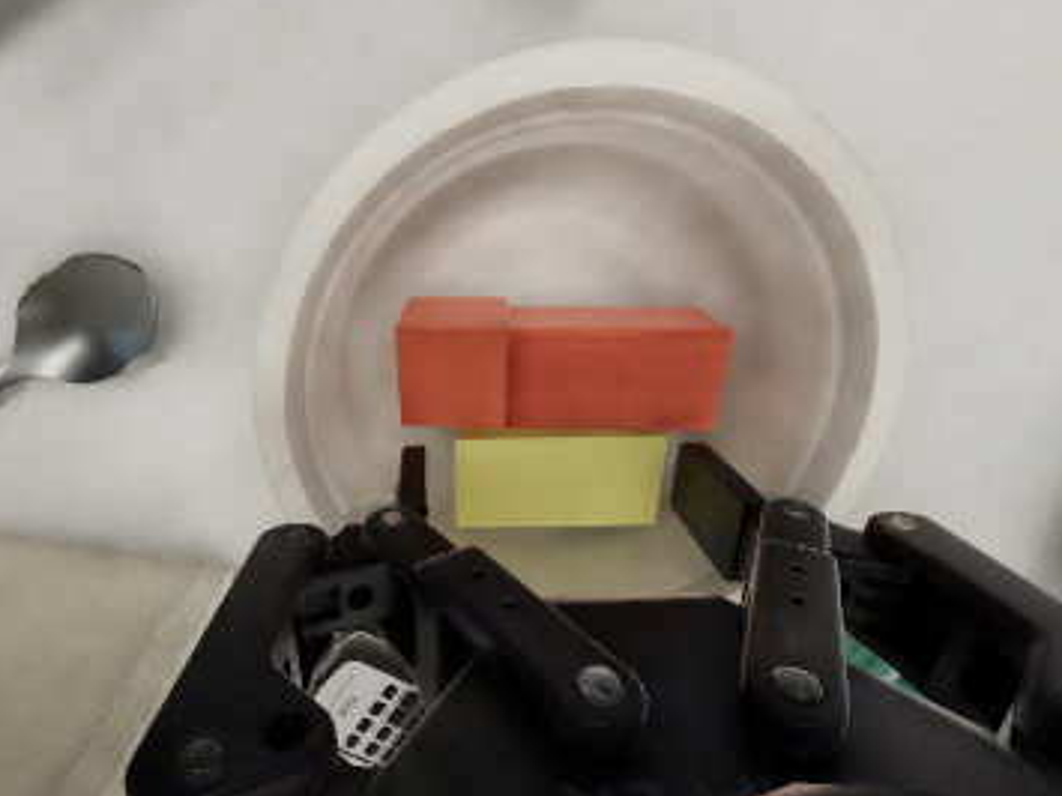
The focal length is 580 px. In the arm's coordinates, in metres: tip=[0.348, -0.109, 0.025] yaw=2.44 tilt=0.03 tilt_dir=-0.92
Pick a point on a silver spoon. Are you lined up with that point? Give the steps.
Silver spoon: at (64, 333)
Going straight down, the gripper lands at: (535, 433)
Offset right in the picture ≈ -0.153 m
Offset up in the picture ≈ 0.031 m
Picture right, in the arm's axes = (cos(yaw), sin(yaw)) = (cos(2.44), sin(2.44)) = (-0.764, 0.645)
Picture up, in the arm's axes = (-sin(yaw), cos(yaw)) = (-0.645, -0.764)
Move = offset right × picture right + offset up × picture up = -0.153 × (-0.764, 0.645) + 0.031 × (-0.645, -0.764) = (0.097, -0.122) m
New position = tip + move = (0.348, -0.109) + (0.097, -0.122) = (0.445, -0.231) m
Distance to move = √(0.097² + (-0.122)²) = 0.156 m
Lined up (within 0.02 m)? 0.156 ≥ 0.02, so no
